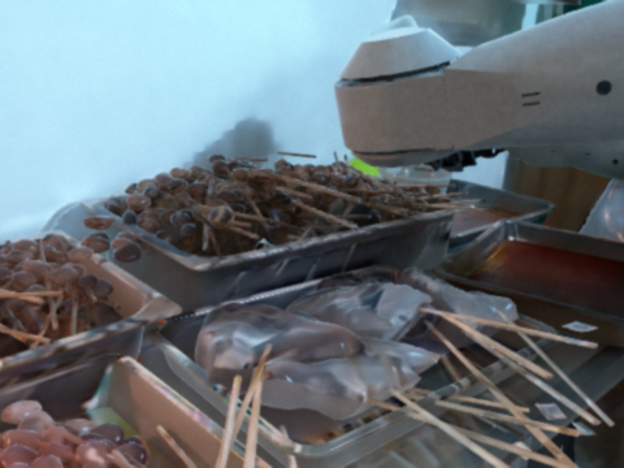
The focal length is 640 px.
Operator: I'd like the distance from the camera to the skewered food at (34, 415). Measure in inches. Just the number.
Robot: 20.4
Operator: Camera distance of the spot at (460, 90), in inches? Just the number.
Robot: 18.8
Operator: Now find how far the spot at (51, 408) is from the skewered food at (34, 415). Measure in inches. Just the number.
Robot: 1.7
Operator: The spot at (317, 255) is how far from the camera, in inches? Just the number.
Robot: 31.1
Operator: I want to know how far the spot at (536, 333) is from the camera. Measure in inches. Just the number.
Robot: 22.5
